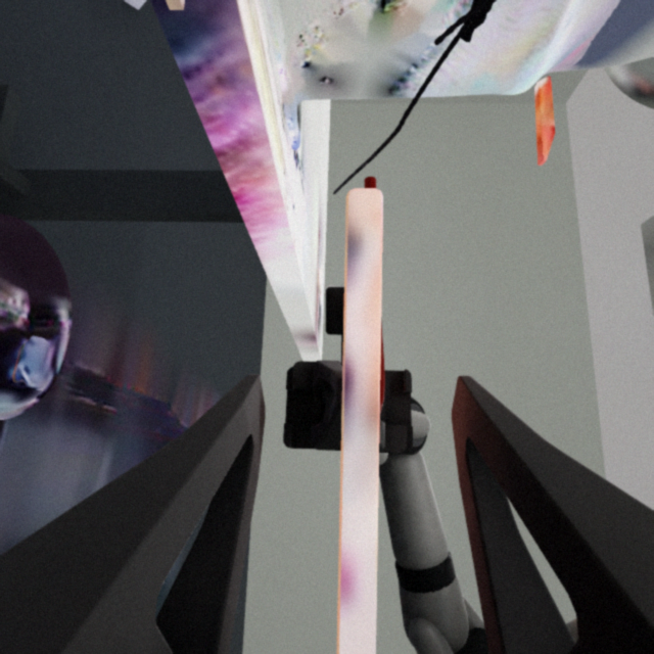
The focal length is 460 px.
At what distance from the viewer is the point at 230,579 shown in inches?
3.61

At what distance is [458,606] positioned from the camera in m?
0.486

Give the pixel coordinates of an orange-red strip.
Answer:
(546,85)

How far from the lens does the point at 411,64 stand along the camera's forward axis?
1.066 ft

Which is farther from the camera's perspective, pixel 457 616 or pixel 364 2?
pixel 457 616

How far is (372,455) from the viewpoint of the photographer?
0.104 m

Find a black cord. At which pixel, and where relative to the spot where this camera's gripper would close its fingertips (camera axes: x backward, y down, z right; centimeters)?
[479, 11], offset (-14.1, -19.5, 7.8)

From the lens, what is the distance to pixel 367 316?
0.106 meters

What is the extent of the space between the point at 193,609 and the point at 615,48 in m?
0.410

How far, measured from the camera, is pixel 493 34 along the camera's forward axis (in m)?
0.298

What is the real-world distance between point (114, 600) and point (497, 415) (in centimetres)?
6.9

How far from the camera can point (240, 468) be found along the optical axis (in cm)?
10.3

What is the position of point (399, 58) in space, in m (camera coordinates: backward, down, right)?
(-0.320, -0.188, 0.051)

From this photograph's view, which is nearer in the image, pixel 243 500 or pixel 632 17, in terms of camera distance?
pixel 243 500

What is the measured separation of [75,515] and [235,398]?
4.1cm

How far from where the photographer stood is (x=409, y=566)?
49.0 cm

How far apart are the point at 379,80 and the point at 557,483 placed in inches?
13.51

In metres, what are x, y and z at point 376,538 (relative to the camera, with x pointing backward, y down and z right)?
(-0.104, 0.048, 0.011)

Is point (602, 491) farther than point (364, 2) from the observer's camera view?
No
